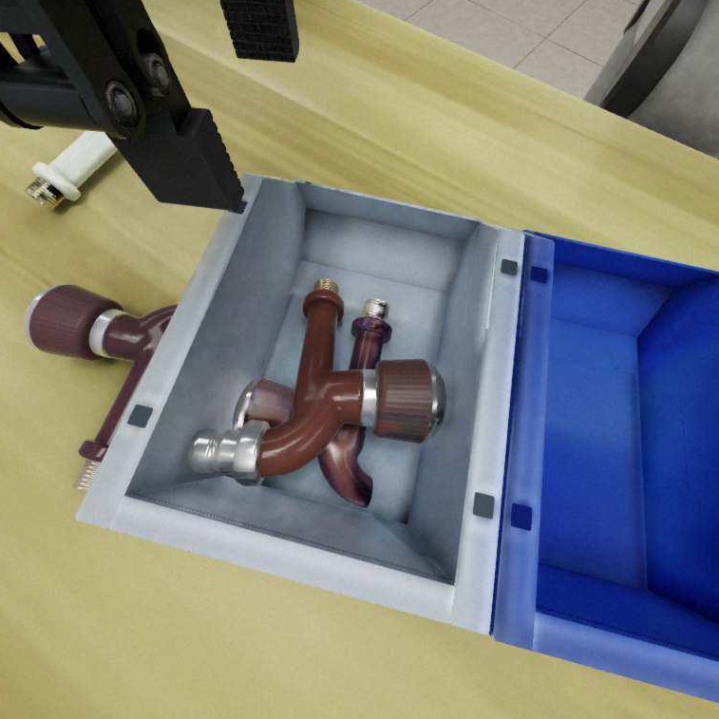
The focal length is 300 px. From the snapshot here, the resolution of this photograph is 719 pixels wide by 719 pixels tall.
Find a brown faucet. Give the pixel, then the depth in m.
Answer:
[255,450], 0.113 m

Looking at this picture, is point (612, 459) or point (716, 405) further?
point (612, 459)

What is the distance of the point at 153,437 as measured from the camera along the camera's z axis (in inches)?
3.84

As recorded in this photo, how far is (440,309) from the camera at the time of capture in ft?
0.646

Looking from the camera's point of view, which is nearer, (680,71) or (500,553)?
(500,553)

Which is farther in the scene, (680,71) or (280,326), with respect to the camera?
(680,71)

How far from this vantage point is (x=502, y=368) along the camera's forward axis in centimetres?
10.6

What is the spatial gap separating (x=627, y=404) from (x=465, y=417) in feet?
0.465

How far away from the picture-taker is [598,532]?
0.160 metres

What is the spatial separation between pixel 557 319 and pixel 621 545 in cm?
13.0

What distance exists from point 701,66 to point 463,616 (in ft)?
1.377

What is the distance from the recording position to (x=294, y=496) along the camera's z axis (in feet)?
0.513

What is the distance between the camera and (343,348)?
0.613 ft

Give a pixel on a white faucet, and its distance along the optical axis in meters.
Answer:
(74, 167), 0.205 meters

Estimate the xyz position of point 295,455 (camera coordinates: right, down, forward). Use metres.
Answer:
(-0.025, 0.037, 0.119)

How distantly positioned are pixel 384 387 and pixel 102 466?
0.099 m

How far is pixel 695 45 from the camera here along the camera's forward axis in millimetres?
240

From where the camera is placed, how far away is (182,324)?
4.24 inches

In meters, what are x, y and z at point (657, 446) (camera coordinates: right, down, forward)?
(0.162, 0.047, 0.165)
